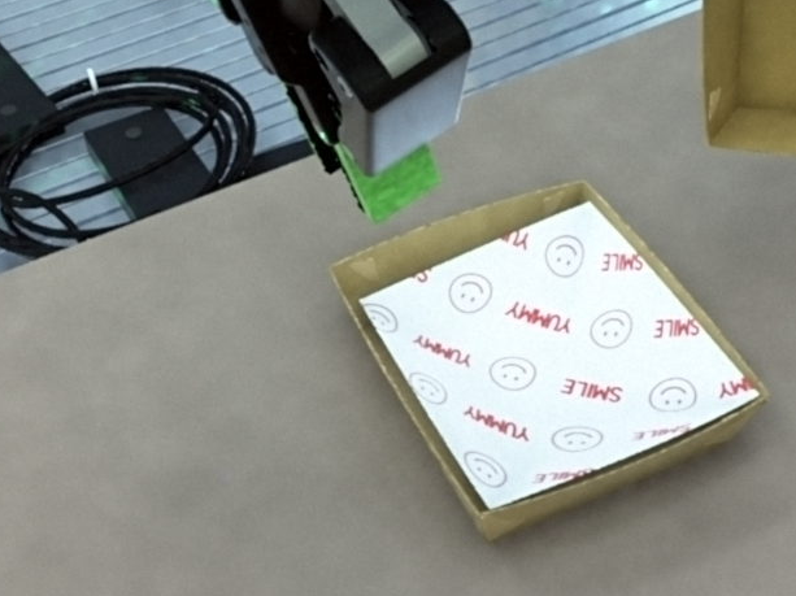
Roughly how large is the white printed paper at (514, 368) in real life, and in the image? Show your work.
Real size ≈ 11.5 cm
Edges: (424, 408), (676, 298)
Size in pixels = sqrt((676 - 424)^2 + (408 - 298)^2) = 275 px
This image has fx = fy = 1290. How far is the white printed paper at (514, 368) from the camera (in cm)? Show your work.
Depth = focal length * real size / size in pixels = 1290 * 11.5 / 275 = 53.9 cm
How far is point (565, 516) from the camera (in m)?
0.497
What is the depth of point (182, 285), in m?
0.589
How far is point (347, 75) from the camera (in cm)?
26.1
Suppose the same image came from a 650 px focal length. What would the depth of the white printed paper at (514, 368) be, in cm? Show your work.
Depth = focal length * real size / size in pixels = 650 * 11.5 / 275 = 27.2 cm
